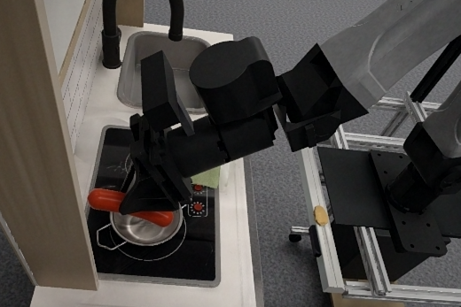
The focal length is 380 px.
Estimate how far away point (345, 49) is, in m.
0.345
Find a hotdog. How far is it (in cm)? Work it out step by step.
Position in the image: (100, 198)
Edge pixels: (87, 197), (120, 202)
Apparent size = sqrt((120 - 87)^2 + (202 - 197)^2) = 33 px
True size: about 3.9 cm
Depth = focal length * true size / apparent size = 380 * 3.9 / 33 = 44.9 cm
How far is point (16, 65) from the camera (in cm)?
20.6
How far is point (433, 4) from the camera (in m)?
0.300
